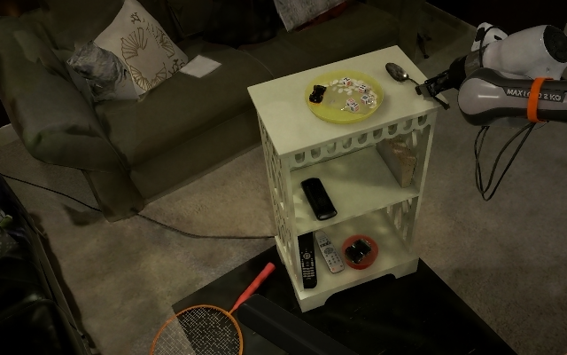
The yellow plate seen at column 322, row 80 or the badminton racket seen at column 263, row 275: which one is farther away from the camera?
the badminton racket
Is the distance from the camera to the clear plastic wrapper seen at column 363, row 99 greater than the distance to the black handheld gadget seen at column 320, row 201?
nope
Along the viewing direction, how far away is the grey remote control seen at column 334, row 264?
1.6 m
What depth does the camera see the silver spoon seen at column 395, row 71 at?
1.2 m
